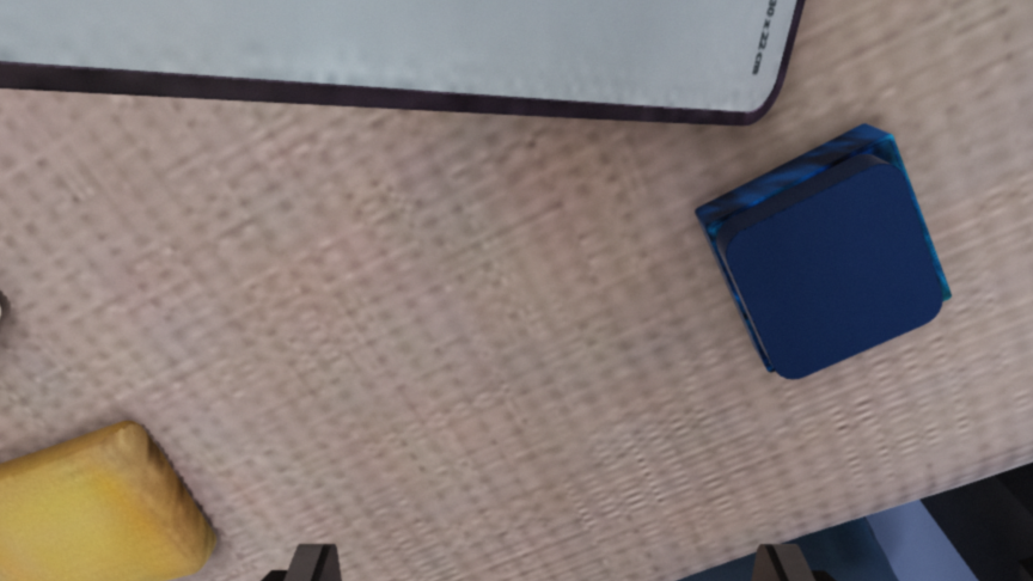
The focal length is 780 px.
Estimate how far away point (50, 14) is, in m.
0.124
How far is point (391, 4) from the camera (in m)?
0.156
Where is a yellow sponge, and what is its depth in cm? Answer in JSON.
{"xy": [47, 550], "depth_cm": 34.4}
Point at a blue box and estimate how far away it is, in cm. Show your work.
Location: (801, 230)
Endpoints: (788, 161), (870, 348)
Span in the image = √((870 − 788)² + (348 − 161)²) = 204 px
True span ≈ 7.1 cm
Distance = focal length × true span / span in the image = 780 × 7.1 / 204 = 27.1 cm
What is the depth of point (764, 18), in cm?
22.1
